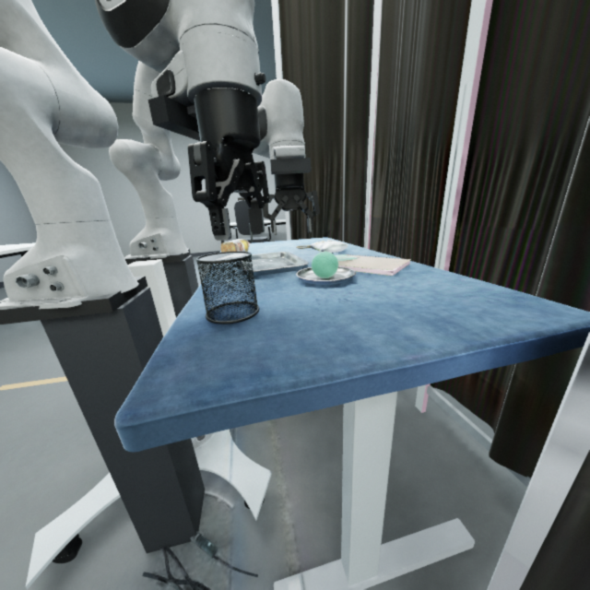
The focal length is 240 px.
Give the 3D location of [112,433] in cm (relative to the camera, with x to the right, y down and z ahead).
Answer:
(-41.5, 31.6, 54.2)

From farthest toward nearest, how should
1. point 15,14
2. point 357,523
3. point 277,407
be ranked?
point 357,523, point 15,14, point 277,407

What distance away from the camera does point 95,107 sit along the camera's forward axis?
0.435 m

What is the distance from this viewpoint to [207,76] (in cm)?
24.9

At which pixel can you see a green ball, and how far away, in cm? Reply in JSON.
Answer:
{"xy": [322, 263], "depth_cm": 52.8}

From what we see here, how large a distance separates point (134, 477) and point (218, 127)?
2.580ft

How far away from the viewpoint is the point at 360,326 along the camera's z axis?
1.081ft

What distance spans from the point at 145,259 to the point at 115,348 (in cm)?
50.5

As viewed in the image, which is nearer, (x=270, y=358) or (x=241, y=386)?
(x=241, y=386)

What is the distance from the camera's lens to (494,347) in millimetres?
273

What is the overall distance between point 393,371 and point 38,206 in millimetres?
598

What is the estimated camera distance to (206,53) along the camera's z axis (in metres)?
0.243

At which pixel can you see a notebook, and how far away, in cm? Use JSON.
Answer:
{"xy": [378, 268], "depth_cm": 57.7}

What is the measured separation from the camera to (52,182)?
39.1 cm

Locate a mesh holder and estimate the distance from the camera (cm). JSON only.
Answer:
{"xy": [224, 261], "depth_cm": 33.1}

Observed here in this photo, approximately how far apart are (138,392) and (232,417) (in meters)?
0.096

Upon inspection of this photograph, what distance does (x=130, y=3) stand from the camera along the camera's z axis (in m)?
0.240

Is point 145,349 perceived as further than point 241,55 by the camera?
Yes

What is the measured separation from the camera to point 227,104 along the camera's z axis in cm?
26.3

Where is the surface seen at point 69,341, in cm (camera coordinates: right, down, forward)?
(-43.6, 9.0, 46.1)

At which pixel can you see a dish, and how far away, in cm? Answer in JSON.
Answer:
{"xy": [311, 277], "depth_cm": 57.5}
